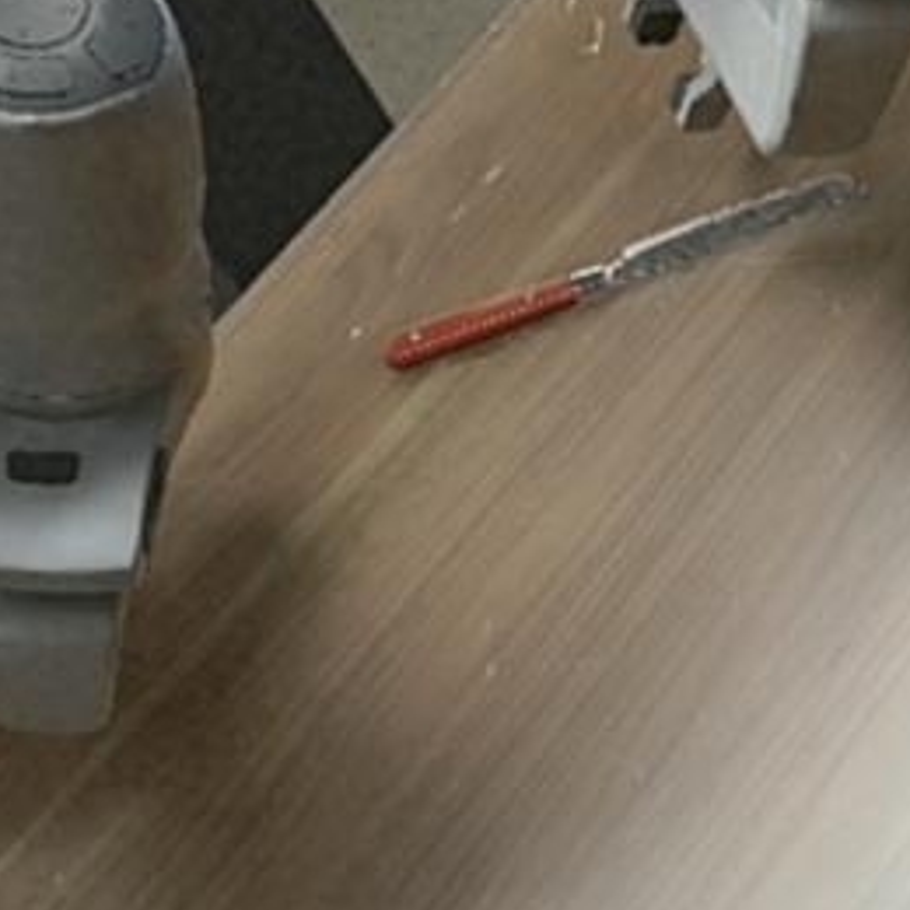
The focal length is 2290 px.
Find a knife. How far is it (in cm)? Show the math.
Position in the image: (726, 222)
Edge pixels: (385, 358), (860, 178)
Apparent size = sqrt((860 - 385)**2 + (358 - 178)**2) = 508 px
Actual size ~ 21.0 cm
Depth = focal length * actual size / apparent size = 2290 * 21.0 / 508 = 94.7 cm
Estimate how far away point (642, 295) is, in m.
0.944
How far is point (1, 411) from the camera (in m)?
0.693
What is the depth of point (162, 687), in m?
0.917
